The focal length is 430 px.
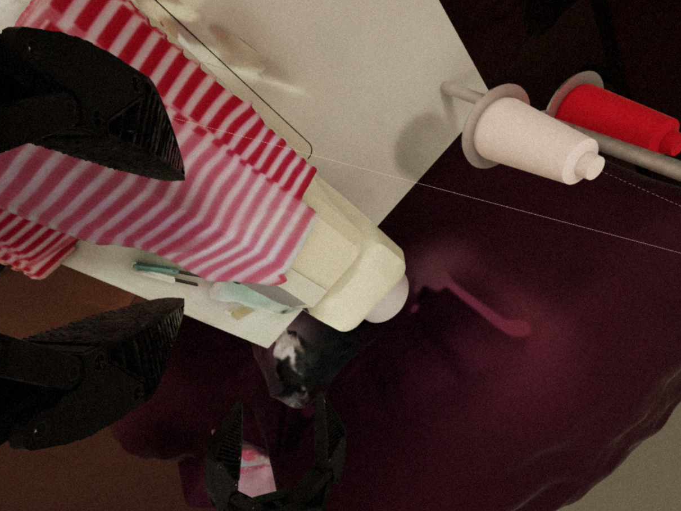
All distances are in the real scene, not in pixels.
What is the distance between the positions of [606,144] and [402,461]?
71.7 centimetres

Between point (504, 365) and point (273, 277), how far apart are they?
2.051 ft

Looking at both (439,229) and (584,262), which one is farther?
(439,229)

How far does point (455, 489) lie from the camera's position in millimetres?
847

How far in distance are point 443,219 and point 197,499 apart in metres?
1.081

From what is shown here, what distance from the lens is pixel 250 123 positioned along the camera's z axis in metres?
0.308

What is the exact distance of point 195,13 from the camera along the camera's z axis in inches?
17.75

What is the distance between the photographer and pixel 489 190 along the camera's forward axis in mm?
1051

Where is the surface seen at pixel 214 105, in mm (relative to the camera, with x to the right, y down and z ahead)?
(-84, -100, 290)

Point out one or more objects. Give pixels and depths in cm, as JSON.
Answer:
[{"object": "teal thread snips", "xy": [146, 270], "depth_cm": 56.6}, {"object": "white thread cone", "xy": [555, 141], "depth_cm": 39.6}]

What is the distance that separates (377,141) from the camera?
0.629 m

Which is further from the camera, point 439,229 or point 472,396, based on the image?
point 439,229

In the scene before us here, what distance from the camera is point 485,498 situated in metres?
0.859

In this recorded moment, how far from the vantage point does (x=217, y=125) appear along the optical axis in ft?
0.963

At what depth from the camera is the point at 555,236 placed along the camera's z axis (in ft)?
2.955

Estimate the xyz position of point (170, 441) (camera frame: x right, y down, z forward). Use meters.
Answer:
(-0.487, 0.533, 1.234)

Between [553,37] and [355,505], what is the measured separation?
1.705m

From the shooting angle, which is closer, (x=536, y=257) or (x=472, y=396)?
(x=472, y=396)
